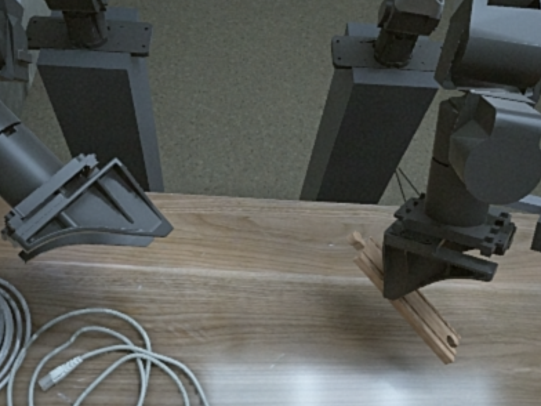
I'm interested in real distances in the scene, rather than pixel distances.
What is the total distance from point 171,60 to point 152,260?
148.3cm

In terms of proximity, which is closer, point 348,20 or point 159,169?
point 159,169

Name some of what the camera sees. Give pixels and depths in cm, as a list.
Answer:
- flat wooden board [438, 332]: 57.7 cm

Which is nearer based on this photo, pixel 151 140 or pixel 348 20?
pixel 151 140

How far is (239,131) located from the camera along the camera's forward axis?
1.88 meters

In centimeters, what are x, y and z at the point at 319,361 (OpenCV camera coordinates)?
(5.7, 18.6, 64.3)

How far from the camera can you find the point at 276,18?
2.18 meters

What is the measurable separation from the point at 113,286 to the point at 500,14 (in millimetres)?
508

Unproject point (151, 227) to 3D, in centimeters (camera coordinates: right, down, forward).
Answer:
(-10.3, 2.1, 46.7)

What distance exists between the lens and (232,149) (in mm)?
1843

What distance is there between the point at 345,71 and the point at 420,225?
50.5 centimetres

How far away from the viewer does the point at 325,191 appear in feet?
3.81

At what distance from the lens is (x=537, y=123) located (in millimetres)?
385

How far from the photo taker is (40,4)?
6.300 ft

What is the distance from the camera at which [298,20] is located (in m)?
2.19

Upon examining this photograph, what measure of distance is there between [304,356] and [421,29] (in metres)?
0.50

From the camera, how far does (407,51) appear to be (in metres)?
0.87

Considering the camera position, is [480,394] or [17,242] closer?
[17,242]
